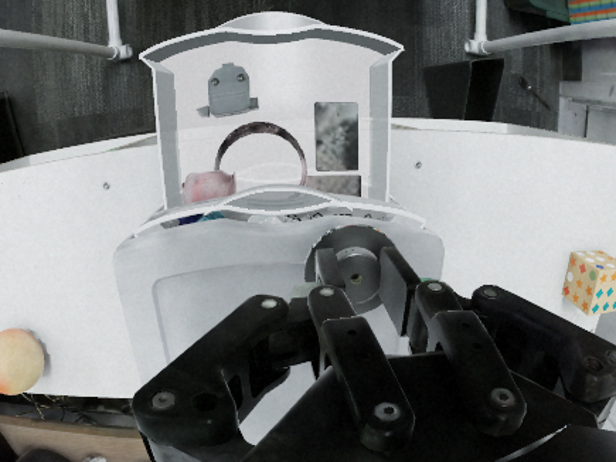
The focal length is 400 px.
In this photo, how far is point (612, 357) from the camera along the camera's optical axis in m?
0.08

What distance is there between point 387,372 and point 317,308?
37 millimetres

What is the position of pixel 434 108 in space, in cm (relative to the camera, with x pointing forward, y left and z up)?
(110.3, -37.3, 36.6)

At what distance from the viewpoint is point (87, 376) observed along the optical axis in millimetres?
411

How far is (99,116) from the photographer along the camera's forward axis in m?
1.04

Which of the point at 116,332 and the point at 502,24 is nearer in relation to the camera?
the point at 116,332

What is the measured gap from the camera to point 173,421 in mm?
71

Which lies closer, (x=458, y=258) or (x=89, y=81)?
(x=458, y=258)

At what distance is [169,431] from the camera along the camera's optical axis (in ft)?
0.23

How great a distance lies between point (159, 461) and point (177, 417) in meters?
0.02

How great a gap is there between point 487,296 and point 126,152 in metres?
0.33

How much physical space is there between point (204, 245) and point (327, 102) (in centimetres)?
14.8

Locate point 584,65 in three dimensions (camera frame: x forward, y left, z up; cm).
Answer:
(99.1, -88.5, 54.7)

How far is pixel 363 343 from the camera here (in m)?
0.09

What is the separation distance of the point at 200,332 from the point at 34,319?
315 mm

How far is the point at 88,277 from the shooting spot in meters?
0.37

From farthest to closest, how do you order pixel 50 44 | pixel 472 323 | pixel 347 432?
1. pixel 50 44
2. pixel 472 323
3. pixel 347 432

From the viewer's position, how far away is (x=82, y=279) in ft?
1.23

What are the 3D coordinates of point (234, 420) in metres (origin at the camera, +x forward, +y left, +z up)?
(0.075, 0.015, -0.039)

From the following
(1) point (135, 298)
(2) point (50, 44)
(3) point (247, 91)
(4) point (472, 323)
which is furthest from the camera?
(2) point (50, 44)

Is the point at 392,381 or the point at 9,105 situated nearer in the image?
the point at 392,381

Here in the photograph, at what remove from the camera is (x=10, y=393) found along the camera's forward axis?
1.083ft

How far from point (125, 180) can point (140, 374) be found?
20.3cm
